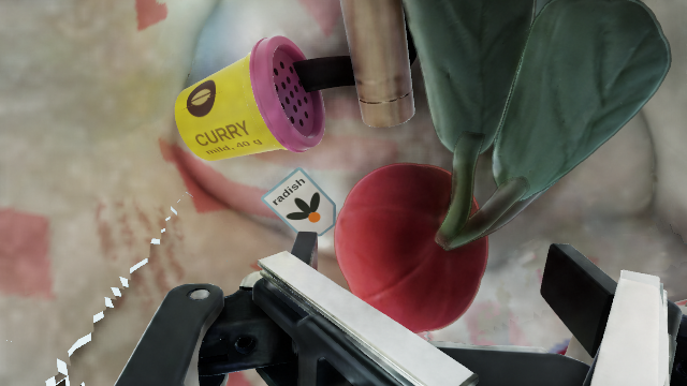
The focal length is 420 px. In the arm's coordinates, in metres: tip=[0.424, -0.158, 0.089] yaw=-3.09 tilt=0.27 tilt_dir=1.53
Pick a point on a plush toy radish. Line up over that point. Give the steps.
Plush toy radish: at (430, 221)
Spot straight below the gripper: (420, 213)
Error right in the image: about 0.006 m
Error up in the image: about -0.004 m
Image right, in the arm's axes = (cos(yaw), sin(yaw)) = (cos(-3.09), sin(-3.09)) = (-0.999, -0.052)
Image up, in the arm's axes = (-sin(yaw), cos(yaw)) = (0.052, -0.999)
Move = error right * image right + error up * image up = 0.006 * (-0.999, -0.052) + (-0.004) * (0.052, -0.999) = (-0.006, 0.004) m
Target = tip + move = (0.424, -0.158) + (-0.006, 0.004) = (0.418, -0.154) m
Distance to move = sqrt((-0.006)^2 + 0.004^2) = 0.007 m
Lined up before moving (within 0.02 m)? 0.007 < 0.02, so yes
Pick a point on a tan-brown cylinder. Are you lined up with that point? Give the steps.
Tan-brown cylinder: at (376, 44)
Spot straight below the gripper: (420, 213)
Error right in the image: about -0.025 m
Error up in the image: about 0.066 m
Image right, in the arm's axes = (cos(yaw), sin(yaw)) = (cos(-3.09), sin(-3.09)) = (-0.999, -0.052)
Image up, in the arm's axes = (-sin(yaw), cos(yaw)) = (0.052, -0.999)
Move = error right * image right + error up * image up = -0.025 * (-0.999, -0.052) + 0.066 * (0.052, -0.999) = (0.028, -0.065) m
Target = tip + move = (0.424, -0.158) + (0.028, -0.065) = (0.452, -0.223) m
Distance to move = sqrt(0.028^2 + (-0.065)^2) = 0.071 m
Lined up (within 0.02 m)? 0.071 >= 0.02, so no
